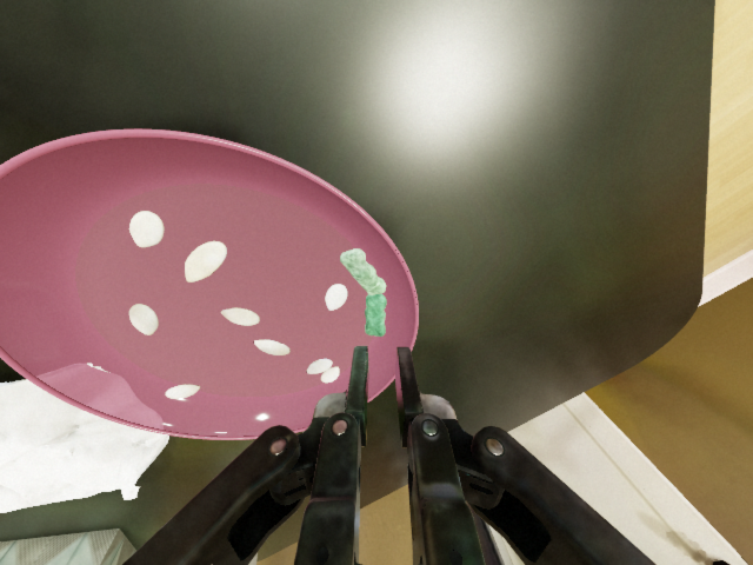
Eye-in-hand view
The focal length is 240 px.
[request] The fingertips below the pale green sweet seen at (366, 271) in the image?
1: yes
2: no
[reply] 1
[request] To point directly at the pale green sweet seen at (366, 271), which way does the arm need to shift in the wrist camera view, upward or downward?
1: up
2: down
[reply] 1
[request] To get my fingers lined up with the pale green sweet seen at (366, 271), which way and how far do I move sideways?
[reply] Left by 0.008 metres.
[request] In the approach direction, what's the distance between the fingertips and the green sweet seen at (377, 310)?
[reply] 0.021 metres.
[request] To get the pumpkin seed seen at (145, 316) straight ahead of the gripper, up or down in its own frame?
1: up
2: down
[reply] 1
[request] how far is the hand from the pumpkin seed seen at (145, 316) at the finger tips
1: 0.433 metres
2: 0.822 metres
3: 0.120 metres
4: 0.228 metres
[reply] 3
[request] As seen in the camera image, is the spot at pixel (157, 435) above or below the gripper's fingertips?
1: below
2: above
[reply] 1
